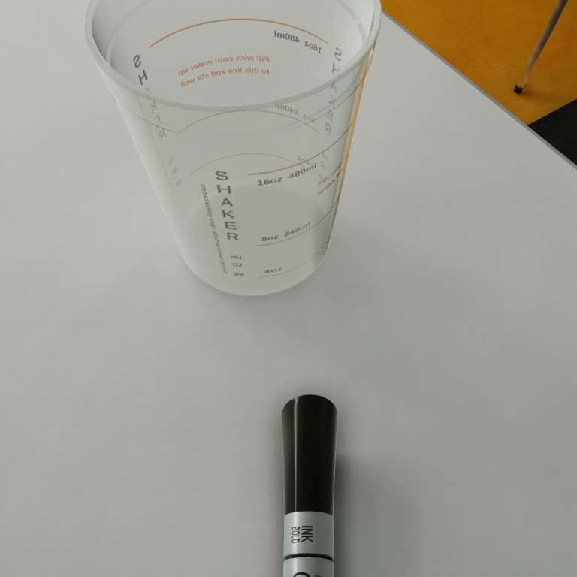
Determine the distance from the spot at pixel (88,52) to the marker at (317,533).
0.300 m
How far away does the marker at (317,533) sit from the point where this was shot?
0.207 m
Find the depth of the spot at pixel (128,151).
0.331 m
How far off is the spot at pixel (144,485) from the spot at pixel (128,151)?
0.172 m
